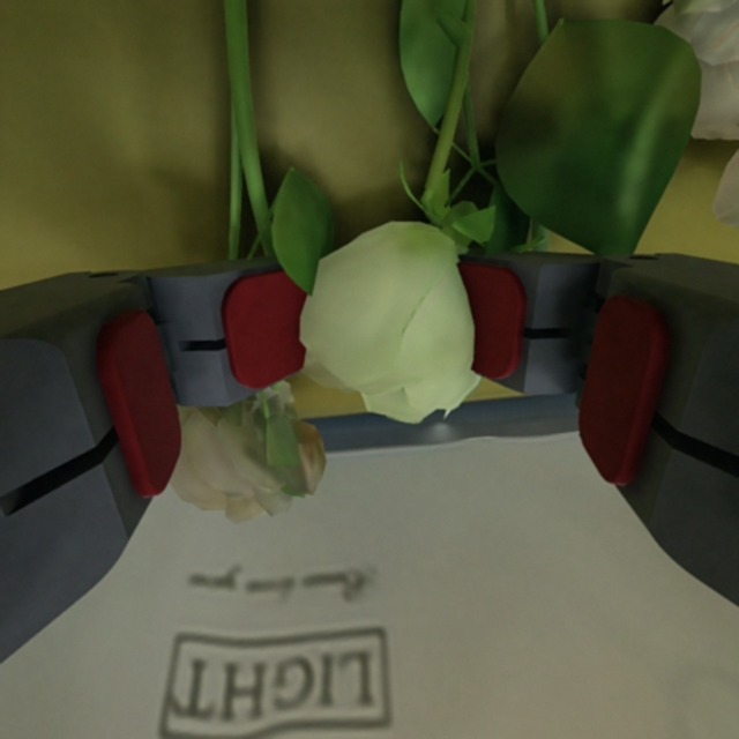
- depth reading for the cream rose seen at (389, 312) (centimeters): 10.7
- the spot at (619, 200) → the spot at (716, 374) length (centimeters): 7.5
- excess range of the spot at (646, 113) relative to the spot at (709, 271) (centimeters): 2.7
- the spot at (338, 87) vs the spot at (716, 374) farther: spot at (338, 87)
- the spot at (461, 12) z-depth (centimeters): 9.5
- Distance (the cream rose seen at (389, 312), the spot at (300, 438)) (centimeters): 7.6
- the spot at (619, 200) z-depth (centimeters): 10.3
- the spot at (338, 87)–the spot at (709, 271) distance (centimeters): 10.4
